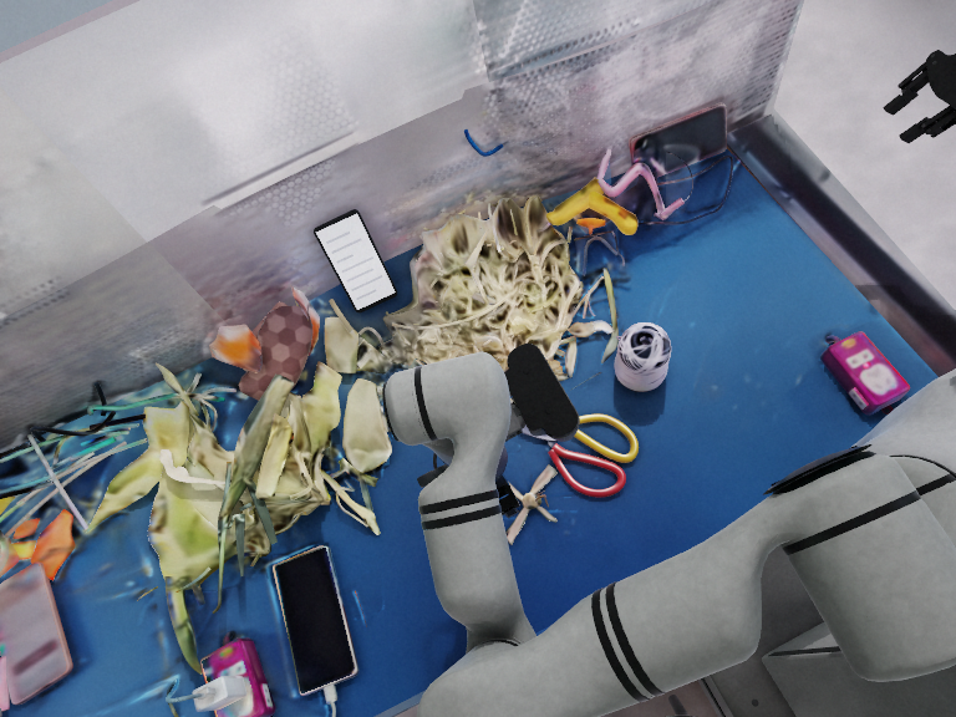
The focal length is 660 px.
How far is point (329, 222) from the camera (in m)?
0.976
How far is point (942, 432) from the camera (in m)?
0.461
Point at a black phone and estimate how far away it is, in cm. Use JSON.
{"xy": [332, 664], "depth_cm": 83.5}
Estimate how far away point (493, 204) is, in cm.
108.1
